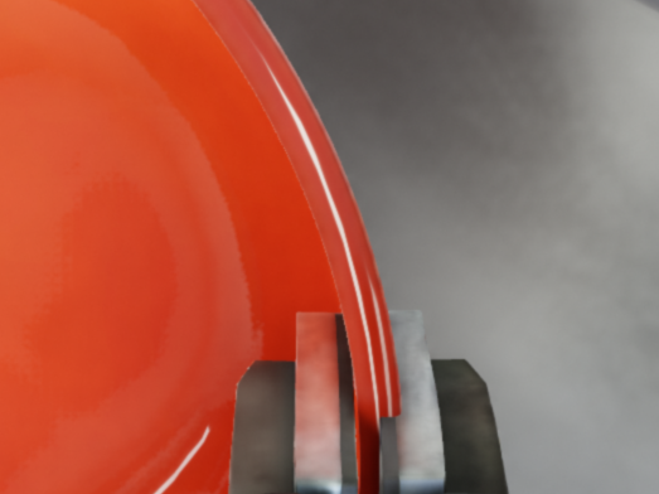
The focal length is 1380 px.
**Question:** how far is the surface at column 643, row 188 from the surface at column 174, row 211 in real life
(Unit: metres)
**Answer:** That's roughly 0.085 metres.

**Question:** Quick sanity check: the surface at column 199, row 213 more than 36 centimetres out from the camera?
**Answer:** no

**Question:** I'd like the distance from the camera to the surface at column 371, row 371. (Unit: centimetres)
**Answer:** That's 14.9 centimetres.

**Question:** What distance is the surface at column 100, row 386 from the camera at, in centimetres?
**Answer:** 23.1 centimetres or so.

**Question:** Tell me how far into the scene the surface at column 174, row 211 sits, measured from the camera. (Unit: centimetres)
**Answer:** About 21.5 centimetres.

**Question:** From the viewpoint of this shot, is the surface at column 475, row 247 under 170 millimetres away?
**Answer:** no

